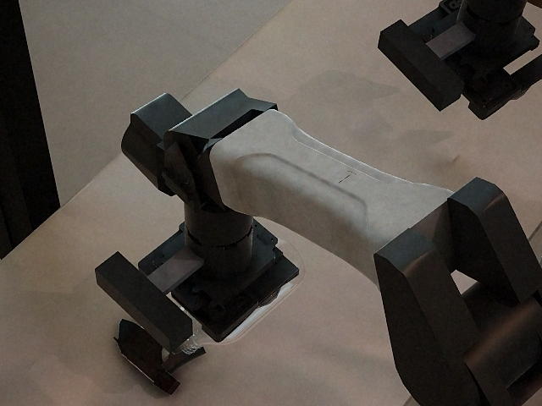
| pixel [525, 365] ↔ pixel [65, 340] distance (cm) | 52.2 |
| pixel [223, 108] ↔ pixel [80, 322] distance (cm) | 35.1 |
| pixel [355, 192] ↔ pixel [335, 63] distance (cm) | 62.3 |
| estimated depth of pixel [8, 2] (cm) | 97.0 |
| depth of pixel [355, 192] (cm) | 68.4 |
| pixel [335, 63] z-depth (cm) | 128.5 |
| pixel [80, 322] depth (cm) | 106.0 |
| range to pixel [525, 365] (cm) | 66.5 |
